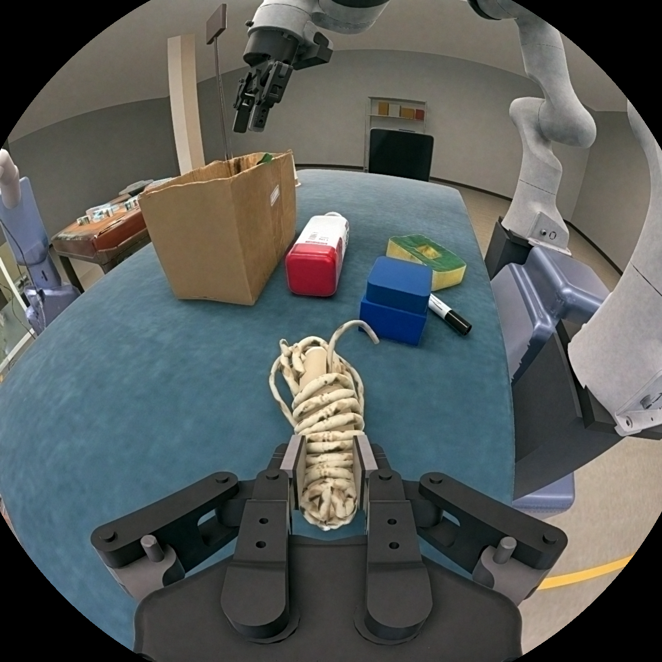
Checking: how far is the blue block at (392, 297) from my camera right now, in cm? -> 23.1 cm
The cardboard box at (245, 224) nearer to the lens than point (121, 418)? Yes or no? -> no
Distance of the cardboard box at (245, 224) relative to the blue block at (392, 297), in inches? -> 6.7 in
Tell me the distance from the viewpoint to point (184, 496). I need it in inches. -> 2.5 in
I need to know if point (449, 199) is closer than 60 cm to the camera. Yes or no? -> no
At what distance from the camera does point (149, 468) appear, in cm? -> 15.6 cm
